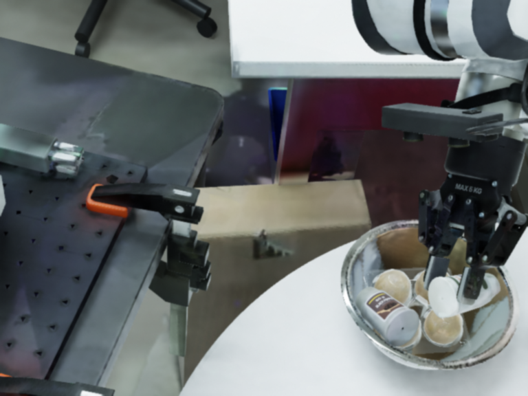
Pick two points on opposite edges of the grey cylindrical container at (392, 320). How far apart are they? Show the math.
True size: about 7.4 cm
Opposite edges: (356, 297), (413, 334)
Apparent size = sqrt((413 - 356)^2 + (334 - 297)^2) = 68 px
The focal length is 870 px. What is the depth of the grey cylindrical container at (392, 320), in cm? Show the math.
Depth = focal length * true size / apparent size = 870 * 7.4 / 68 = 94.7 cm
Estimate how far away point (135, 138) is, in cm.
87.1
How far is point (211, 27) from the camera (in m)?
2.473
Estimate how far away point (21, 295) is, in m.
0.724
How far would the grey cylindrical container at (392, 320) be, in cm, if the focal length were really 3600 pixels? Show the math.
Depth = focal length * true size / apparent size = 3600 * 7.4 / 68 = 391.8 cm
